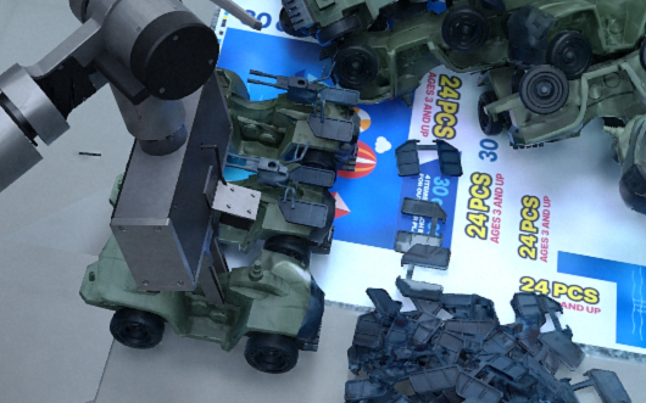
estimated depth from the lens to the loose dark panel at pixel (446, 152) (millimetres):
1283
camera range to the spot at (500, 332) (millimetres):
1142
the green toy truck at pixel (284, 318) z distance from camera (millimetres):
1051
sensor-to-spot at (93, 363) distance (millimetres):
1915
